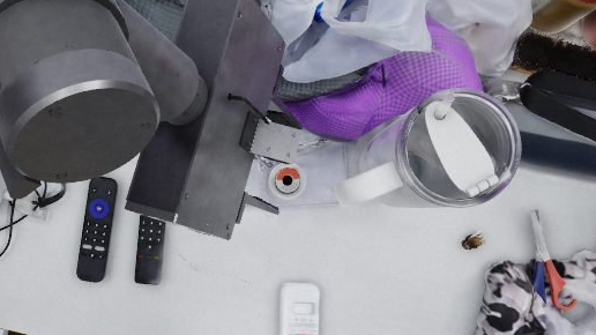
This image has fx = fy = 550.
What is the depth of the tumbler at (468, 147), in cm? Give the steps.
Actual size ~ 10.2 cm
Edge pixels: (397, 147), (520, 147)
Size in the image = 520 - 397 = 123 px
Distance = focal length * actual size / size in the image = 550 * 10.2 / 123 = 45.6 cm
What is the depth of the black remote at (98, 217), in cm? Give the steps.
Actual size ~ 14.1 cm
Edge pixels: (89, 281), (105, 176)
Size in the image = sqrt((105 - 89)**2 + (281 - 176)**2) = 106 px
Distance = focal length * actual size / size in the image = 550 * 14.1 / 106 = 73.2 cm
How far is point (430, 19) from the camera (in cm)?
61.6
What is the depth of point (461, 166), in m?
0.465
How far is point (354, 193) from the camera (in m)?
0.508
